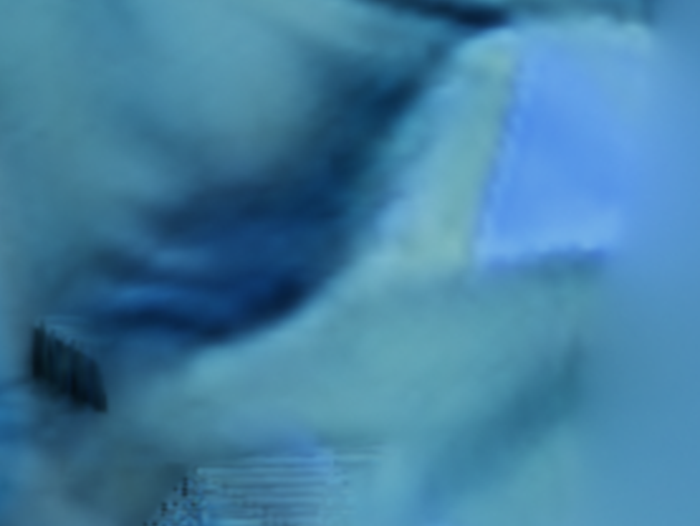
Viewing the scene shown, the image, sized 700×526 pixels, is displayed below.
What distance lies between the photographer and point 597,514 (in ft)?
1.080

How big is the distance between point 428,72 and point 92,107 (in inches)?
2.54

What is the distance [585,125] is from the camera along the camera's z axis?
337 mm

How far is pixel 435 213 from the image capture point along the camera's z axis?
0.302 metres

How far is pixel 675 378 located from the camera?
1.197ft

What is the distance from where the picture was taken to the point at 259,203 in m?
0.333

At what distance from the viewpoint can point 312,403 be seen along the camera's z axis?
293mm

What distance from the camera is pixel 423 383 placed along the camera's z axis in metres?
0.310

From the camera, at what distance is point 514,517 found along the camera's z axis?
0.305 m

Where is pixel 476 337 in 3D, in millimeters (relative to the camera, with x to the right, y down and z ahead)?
(23, 14, 318)

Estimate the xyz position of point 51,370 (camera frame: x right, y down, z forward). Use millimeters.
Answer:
(-55, 20, 310)

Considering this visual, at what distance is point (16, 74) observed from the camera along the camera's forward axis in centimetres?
31.5

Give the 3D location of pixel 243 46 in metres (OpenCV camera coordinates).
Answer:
(-0.021, -0.042, 0.334)
